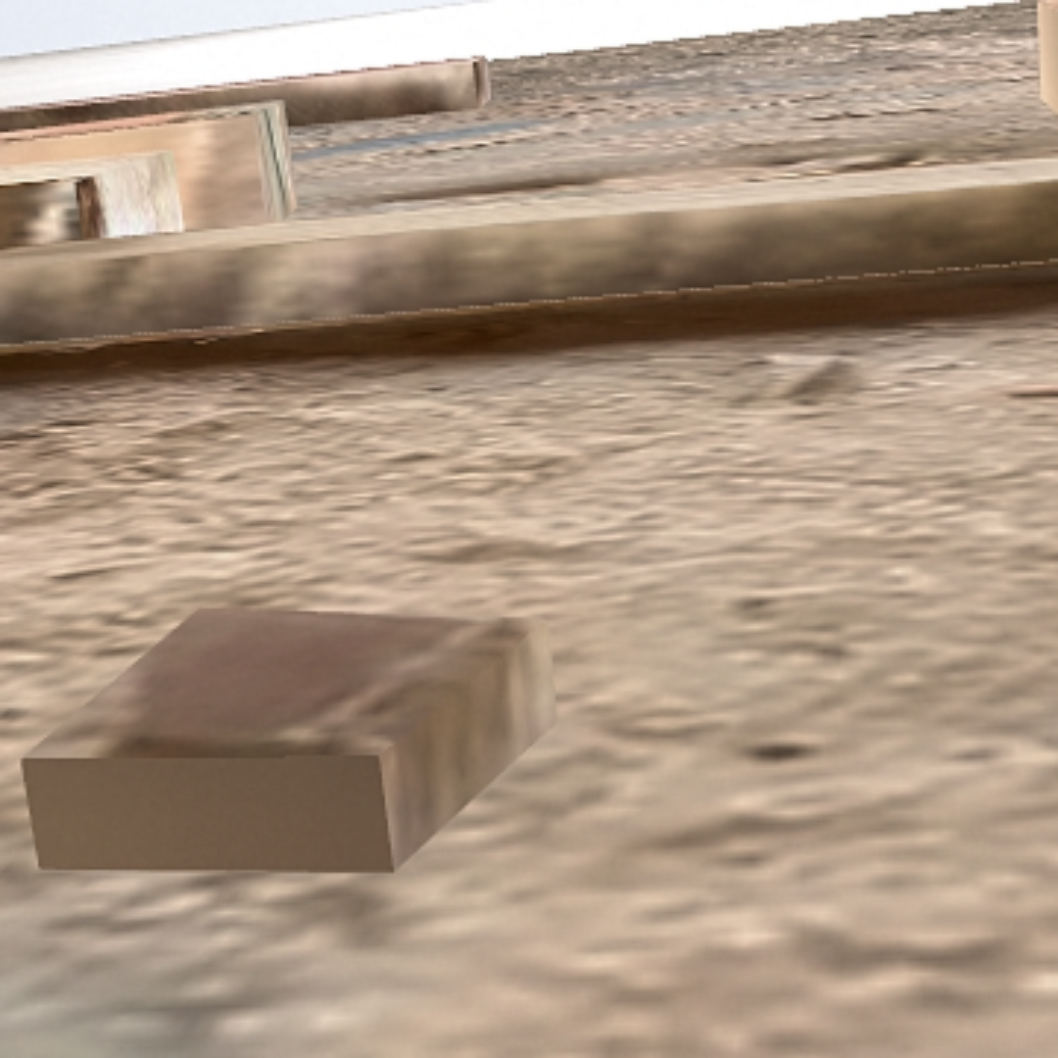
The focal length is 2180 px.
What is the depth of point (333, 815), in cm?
22.6
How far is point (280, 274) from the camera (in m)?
0.58
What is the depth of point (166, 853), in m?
0.23
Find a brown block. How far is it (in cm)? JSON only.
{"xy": [280, 771], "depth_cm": 22.6}
